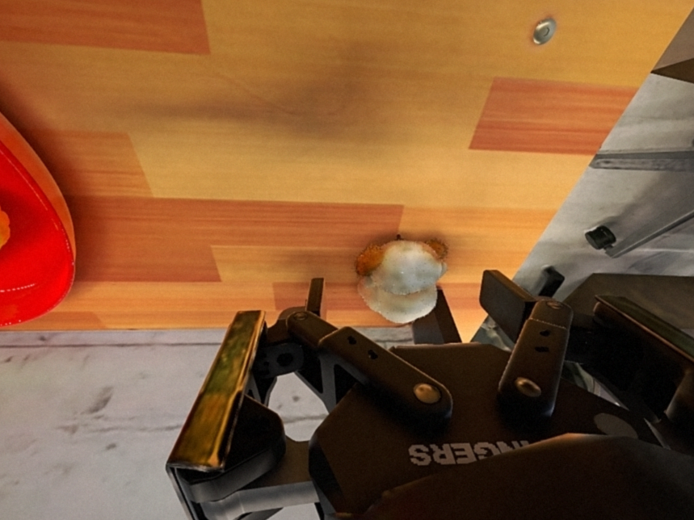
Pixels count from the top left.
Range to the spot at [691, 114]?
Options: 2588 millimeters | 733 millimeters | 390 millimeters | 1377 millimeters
733 millimeters
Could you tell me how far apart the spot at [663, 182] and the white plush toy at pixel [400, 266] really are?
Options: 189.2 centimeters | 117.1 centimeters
117.1 centimeters
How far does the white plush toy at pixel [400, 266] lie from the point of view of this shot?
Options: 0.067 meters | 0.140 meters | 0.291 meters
0.140 meters
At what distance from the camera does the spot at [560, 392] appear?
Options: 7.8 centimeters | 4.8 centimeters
7.8 centimeters
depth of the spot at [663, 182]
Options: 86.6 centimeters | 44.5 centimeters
86.6 centimeters
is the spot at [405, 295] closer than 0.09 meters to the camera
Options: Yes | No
No
